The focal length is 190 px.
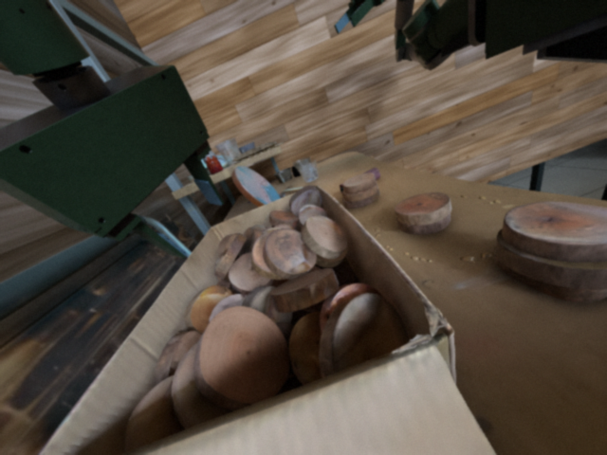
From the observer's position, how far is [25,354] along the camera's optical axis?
25.3cm

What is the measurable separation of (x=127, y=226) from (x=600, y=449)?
13.19 inches

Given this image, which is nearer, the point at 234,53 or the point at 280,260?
the point at 280,260

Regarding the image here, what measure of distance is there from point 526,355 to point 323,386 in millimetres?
150

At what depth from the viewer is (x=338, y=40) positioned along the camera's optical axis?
930 millimetres

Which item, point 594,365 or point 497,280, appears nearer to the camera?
point 594,365

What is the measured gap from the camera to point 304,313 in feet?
0.961

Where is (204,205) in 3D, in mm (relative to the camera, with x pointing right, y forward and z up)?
(-451, 877, 101)

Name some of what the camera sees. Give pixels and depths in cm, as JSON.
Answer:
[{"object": "wooden disc", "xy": [237, 347], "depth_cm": 18.0}, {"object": "painted round board", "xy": [261, 195], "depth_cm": 56.2}]

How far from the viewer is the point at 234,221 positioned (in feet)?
1.440

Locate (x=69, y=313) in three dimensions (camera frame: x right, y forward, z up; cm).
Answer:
(-37.5, 31.0, -13.8)

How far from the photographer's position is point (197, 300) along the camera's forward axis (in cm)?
25.9

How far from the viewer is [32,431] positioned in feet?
0.777

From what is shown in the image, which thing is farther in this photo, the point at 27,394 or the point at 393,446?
the point at 27,394

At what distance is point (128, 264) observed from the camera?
1.420 ft

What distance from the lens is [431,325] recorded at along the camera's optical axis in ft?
0.347

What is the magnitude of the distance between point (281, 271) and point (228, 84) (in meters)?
1.115

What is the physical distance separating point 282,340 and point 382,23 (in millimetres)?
1365
